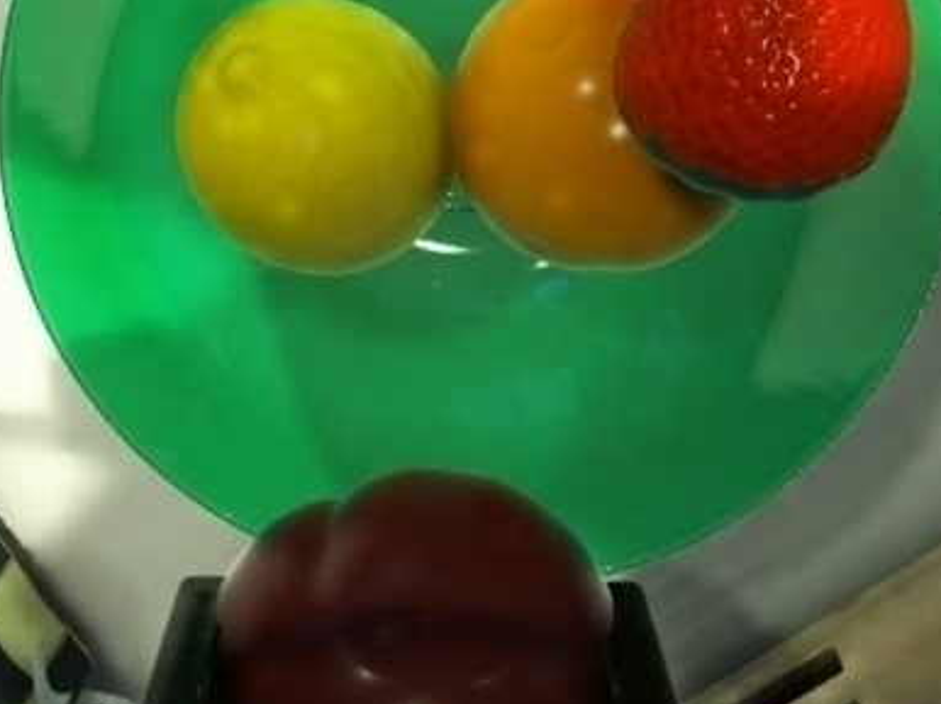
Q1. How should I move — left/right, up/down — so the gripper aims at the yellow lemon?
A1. 0.8 inches left, then 2.0 inches up.

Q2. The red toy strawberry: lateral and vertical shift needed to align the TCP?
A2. 1.8 inches right, then 3.1 inches up.

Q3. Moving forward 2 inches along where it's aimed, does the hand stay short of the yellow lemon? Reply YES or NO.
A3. YES.

